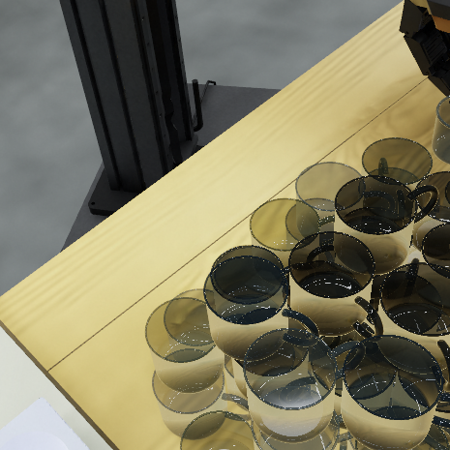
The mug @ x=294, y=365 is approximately six centimetres in width.
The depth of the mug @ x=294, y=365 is forty-eight centimetres.
